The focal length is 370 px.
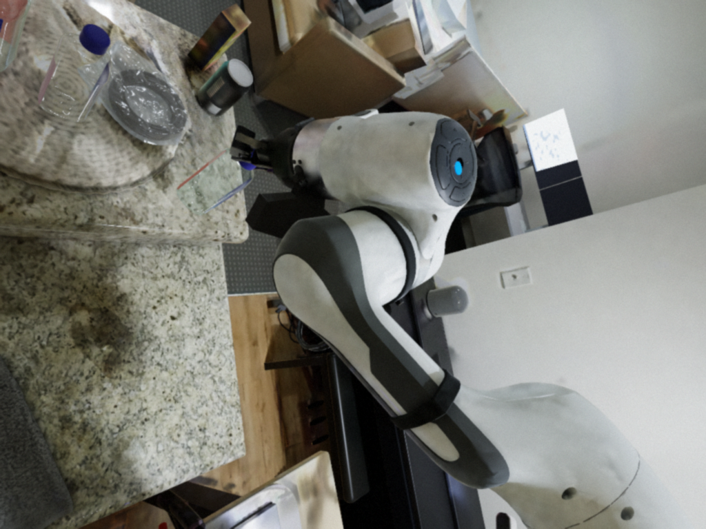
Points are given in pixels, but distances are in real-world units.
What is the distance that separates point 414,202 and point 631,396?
1456mm

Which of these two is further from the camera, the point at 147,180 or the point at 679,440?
the point at 679,440

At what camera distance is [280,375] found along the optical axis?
1934mm

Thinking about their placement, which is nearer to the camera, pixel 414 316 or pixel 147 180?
pixel 147 180

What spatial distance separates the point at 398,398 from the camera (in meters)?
0.279

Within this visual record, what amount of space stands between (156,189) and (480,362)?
1469mm

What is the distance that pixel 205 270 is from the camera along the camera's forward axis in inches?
32.79

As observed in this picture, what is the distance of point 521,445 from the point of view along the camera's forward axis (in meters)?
0.262

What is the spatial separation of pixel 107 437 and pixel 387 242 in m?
0.632

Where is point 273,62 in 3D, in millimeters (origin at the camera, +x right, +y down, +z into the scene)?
(-465, -1182, 2133)

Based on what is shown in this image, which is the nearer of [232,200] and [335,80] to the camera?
[232,200]

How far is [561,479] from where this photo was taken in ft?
0.854

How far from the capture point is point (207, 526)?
0.705 meters

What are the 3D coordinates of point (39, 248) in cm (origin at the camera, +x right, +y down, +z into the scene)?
(-53.0, -2.7, 61.7)

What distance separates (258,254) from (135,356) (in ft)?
4.420

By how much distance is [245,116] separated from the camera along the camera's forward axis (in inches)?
85.74

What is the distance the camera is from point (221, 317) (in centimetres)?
83.6

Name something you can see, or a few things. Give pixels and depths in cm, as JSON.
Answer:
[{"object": "black canister", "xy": [222, 83], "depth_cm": 73.0}, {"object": "grey rounded cylinder", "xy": [440, 301], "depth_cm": 162.4}, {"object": "clear water bottle", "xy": [84, 71], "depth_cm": 49.5}, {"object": "plastic wrapped grey disc", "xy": [147, 93], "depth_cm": 66.8}]
